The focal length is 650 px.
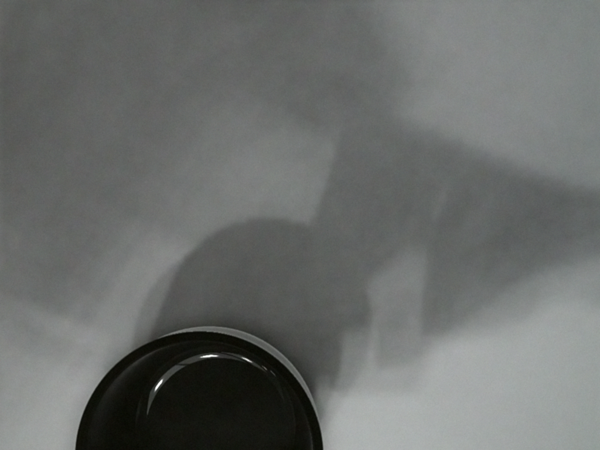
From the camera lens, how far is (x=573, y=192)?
0.526 ft

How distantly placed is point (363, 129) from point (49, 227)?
82 mm

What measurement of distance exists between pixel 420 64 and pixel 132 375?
0.333ft

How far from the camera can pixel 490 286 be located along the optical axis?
161 millimetres

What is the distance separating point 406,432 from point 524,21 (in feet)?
0.347

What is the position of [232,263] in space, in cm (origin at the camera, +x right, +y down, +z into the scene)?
(-1.7, 1.0, 16.2)

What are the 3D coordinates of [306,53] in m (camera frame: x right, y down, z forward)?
(0.002, -0.043, 0.162)

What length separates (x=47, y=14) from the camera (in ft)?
0.539

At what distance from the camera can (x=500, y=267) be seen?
16.1cm

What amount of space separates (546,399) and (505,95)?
0.075m

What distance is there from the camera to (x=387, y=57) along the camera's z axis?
0.162 m

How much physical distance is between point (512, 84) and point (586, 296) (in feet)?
0.181

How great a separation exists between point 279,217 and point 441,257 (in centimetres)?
4.1

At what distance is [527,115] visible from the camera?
0.161 meters

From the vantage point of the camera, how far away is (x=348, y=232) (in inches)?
6.37

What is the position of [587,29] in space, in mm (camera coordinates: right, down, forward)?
(71, -48, 161)

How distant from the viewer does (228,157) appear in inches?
6.40

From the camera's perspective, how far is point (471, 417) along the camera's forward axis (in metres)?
0.161
